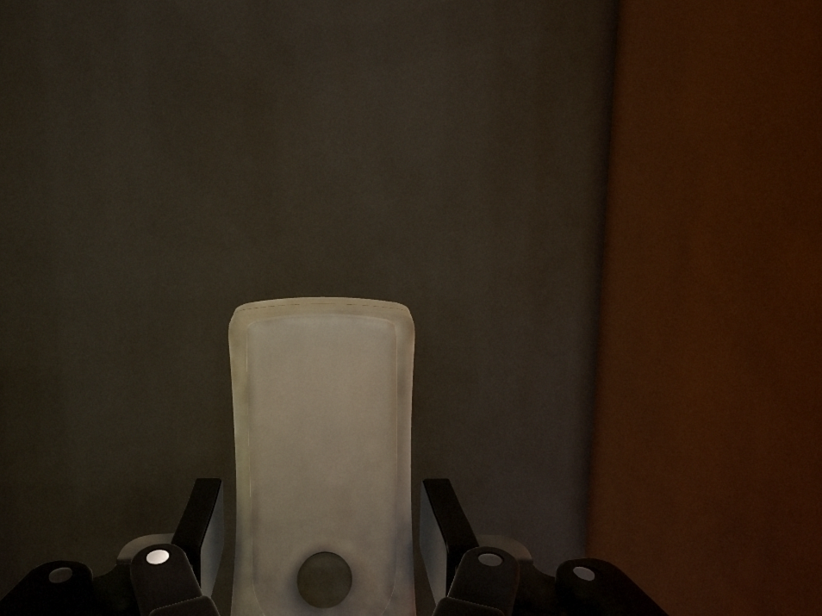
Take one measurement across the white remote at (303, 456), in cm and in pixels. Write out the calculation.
Actual span ≈ 4.4 cm
Opposite edges: (235, 457), (410, 456)
Apparent span = √((410 − 235)² + (457 − 456)²) = 175 px
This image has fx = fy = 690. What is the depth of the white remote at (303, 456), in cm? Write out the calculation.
Depth = focal length × actual span ÷ apparent span = 690 × 4.4 ÷ 175 = 17.3 cm
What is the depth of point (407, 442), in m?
0.172
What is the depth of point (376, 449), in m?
0.168
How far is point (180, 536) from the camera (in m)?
0.159
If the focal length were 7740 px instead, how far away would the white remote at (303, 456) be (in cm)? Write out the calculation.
Depth = focal length × actual span ÷ apparent span = 7740 × 4.4 ÷ 175 = 194.6 cm
